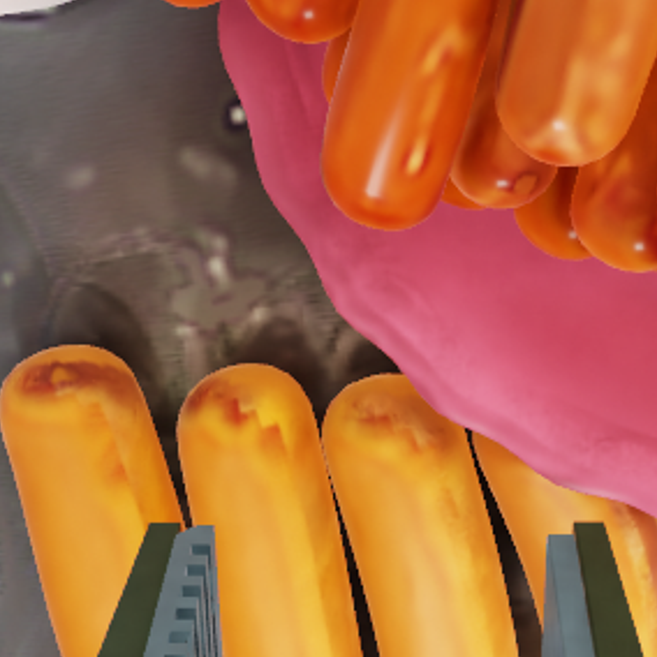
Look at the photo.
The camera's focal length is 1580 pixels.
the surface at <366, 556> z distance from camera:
34.6 centimetres
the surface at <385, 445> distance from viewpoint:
33.5 centimetres
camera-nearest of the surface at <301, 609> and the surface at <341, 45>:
The surface at <341, 45>
